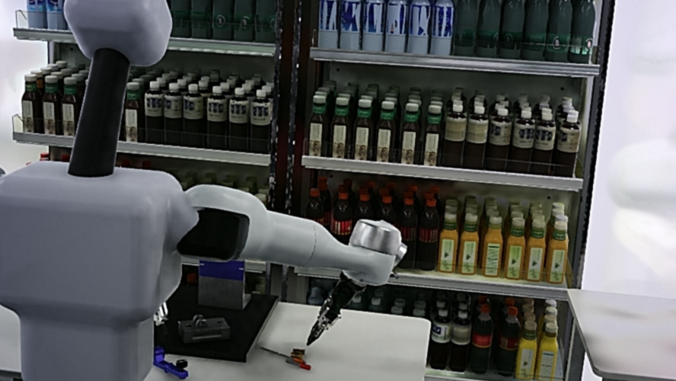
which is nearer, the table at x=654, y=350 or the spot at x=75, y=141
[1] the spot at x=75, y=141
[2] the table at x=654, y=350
1
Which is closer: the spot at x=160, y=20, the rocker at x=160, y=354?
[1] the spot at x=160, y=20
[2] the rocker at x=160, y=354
1
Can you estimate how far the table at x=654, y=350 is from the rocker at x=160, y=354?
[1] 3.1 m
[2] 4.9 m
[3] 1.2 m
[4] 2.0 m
3
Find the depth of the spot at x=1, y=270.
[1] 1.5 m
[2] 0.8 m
1
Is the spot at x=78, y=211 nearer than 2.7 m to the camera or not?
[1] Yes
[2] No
1
